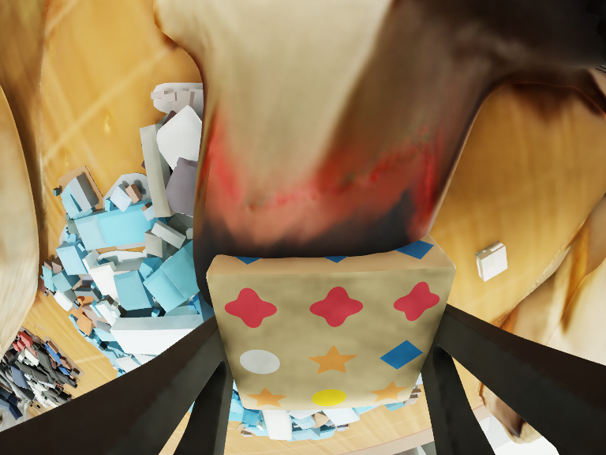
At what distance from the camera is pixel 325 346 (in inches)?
2.54

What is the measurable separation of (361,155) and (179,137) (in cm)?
6.1

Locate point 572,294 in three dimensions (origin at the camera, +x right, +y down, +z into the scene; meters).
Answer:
(0.153, 0.038, 0.107)

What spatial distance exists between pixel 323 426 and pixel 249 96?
0.695ft

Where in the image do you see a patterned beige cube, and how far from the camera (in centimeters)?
[358, 344], 6.5 centimeters

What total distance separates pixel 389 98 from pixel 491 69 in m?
0.055

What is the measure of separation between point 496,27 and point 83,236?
188 mm

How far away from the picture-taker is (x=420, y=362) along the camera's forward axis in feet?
0.227

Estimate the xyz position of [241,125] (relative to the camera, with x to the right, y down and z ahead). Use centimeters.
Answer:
(-1.4, -2.3, 6.2)

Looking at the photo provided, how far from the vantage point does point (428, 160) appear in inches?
2.52

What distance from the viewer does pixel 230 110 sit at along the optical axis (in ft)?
0.208

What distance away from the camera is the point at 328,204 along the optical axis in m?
0.060

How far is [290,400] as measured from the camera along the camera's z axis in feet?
0.247

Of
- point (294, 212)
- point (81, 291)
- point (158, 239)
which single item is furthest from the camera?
point (81, 291)

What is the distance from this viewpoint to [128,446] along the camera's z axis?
0.024 m

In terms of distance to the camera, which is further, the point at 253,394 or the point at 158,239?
the point at 158,239

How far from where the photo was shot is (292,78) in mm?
59

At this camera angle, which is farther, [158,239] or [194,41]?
[158,239]
